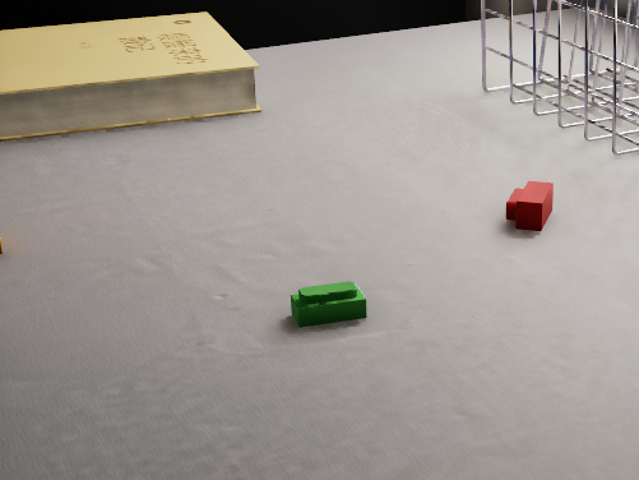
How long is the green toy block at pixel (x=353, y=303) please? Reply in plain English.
The actual length of the green toy block at pixel (x=353, y=303) is close to 3.2 centimeters.
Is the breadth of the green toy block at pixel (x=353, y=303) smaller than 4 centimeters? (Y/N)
Y.
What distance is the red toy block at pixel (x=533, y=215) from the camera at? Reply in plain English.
The camera sees the red toy block at pixel (x=533, y=215) at a depth of 67.2 centimeters.
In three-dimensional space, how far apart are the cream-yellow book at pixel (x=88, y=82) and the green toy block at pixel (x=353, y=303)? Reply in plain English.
As the crow flies, the cream-yellow book at pixel (x=88, y=82) to the green toy block at pixel (x=353, y=303) is 32.0 centimeters.
